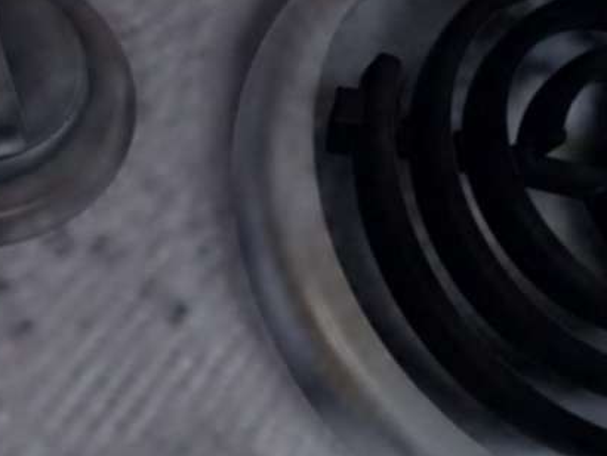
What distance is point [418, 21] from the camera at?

13.0 centimetres or so.

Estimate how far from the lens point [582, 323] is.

11.9 centimetres.

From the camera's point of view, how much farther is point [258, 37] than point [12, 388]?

Around 3.6 centimetres deeper.

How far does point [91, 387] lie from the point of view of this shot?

It's about 9.2 centimetres away.

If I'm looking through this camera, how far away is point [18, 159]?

It's roughly 8.9 centimetres from the lens.

